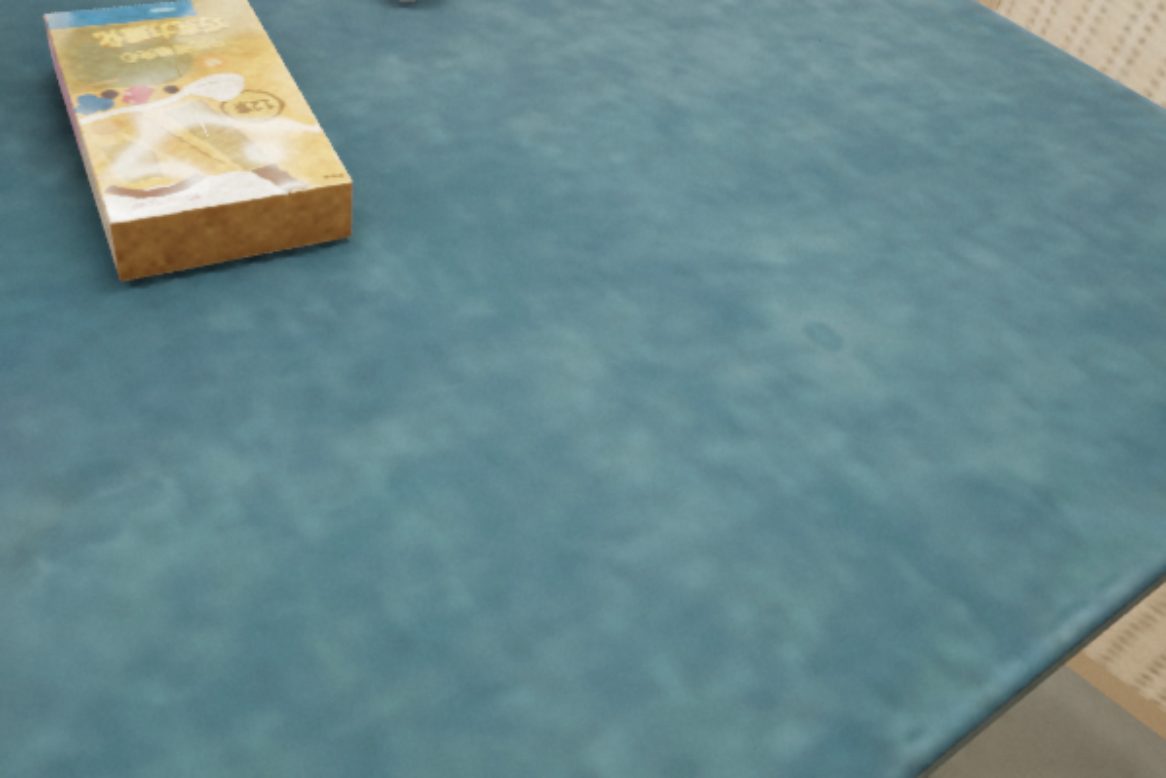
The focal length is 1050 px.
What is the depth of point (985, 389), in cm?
39.8
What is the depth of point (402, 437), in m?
0.342
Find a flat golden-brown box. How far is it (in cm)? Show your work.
Location: (162, 131)
Edges: (80, 149), (307, 103)
Apparent size = √((307 - 80)² + (149 - 103)²) = 232 px
True size ≈ 8.8 cm
Depth = focal length × true size / apparent size = 1050 × 8.8 / 232 = 39.8 cm
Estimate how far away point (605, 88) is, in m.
0.523
